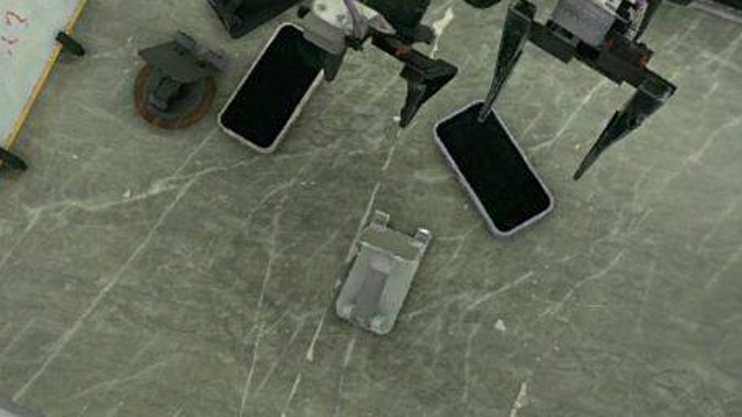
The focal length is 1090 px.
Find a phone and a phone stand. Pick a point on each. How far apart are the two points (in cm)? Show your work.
Phone: pixel (498, 191), depth ≈ 120.5 cm
Phone stand: pixel (178, 94), depth ≈ 125.2 cm
Offset in the image plane ≈ 37.8 cm
Depth offset = 125.2 - 120.5 = 4.7 cm
Total distance = √(offset in the image plane² + depth offset²) = √(37.8² + 4.7²) = 38.1 cm
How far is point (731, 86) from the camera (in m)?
1.25
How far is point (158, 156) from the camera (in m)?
1.24
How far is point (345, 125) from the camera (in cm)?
124.7
